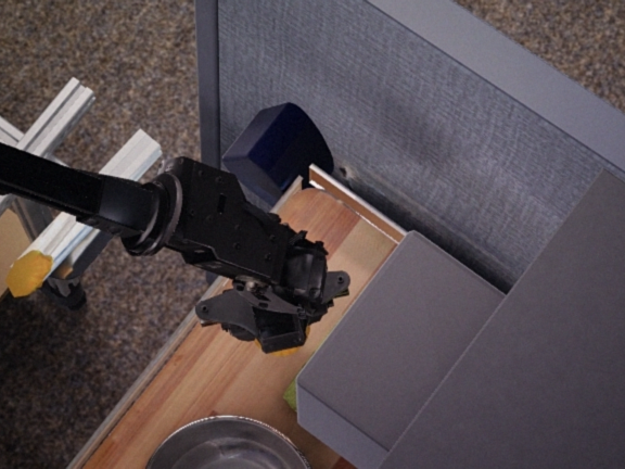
Would you say point (185, 137) lies more than 3 metres from where the camera is? Answer yes or no.
no

Point (623, 362) and point (64, 16): which one is nearer to the camera?
point (623, 362)

Say the depth of point (165, 93). (Unit: m)
~2.08 metres

Estimate depth: point (309, 213). (Unit: m)
~1.50 metres

Work out how far point (543, 68) is from point (309, 213). (Unit: m)
~0.28 metres

How far from the camera would you say point (543, 68) is? (Unit: m)
~1.27 metres

Could you tell me how far apart point (64, 16) and point (532, 446) really are? (Unit: m)
~1.27 metres

In this picture, how far from the camera is point (532, 446)? (Unit: m)
~0.92 metres

